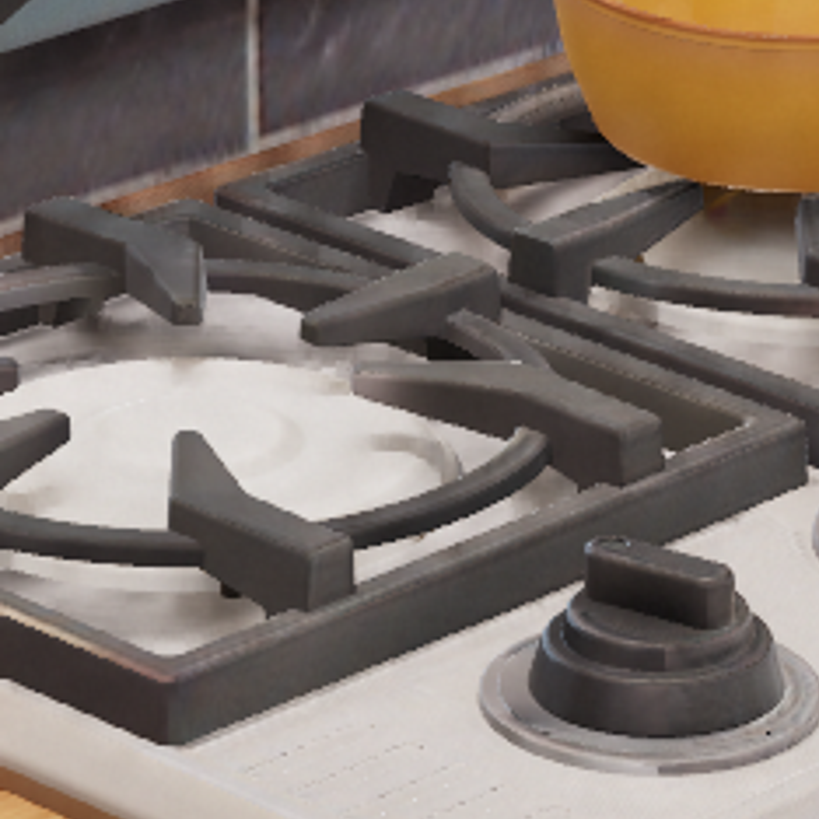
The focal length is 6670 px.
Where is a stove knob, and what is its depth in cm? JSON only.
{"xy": [617, 642], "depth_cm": 92.9}
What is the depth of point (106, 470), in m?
0.99
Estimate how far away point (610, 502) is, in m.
0.99
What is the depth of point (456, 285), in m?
1.04
